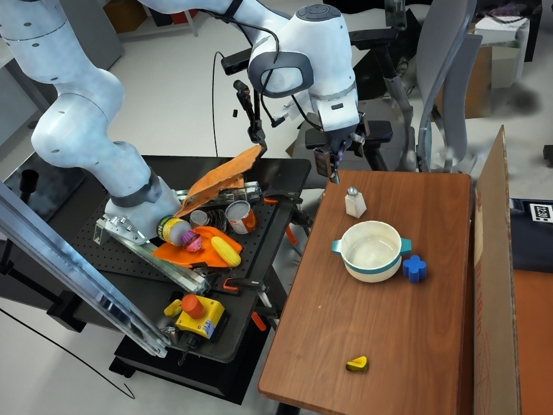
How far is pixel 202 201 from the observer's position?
3.545 feet

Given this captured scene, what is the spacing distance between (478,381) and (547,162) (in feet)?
5.167

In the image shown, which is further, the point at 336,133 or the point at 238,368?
the point at 238,368

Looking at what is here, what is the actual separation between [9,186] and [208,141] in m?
1.603

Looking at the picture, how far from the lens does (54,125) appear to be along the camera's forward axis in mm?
755

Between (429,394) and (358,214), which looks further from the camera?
(358,214)

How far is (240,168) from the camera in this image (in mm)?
1093

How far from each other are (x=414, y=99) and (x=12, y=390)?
2.552 metres

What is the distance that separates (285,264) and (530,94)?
1629 millimetres

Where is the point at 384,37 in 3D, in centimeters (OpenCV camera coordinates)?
(39.5, -62.0, 147.9)

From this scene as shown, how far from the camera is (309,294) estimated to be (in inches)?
34.07

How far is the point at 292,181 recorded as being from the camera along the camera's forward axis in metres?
1.126

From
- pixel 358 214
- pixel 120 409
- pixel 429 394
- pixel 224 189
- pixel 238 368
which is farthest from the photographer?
pixel 120 409

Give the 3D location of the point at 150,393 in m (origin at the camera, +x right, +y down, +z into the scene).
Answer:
(-0.501, 0.742, 1.616)

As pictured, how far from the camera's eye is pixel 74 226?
1.273 meters

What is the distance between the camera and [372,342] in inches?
29.93

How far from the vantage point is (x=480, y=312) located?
0.735 m
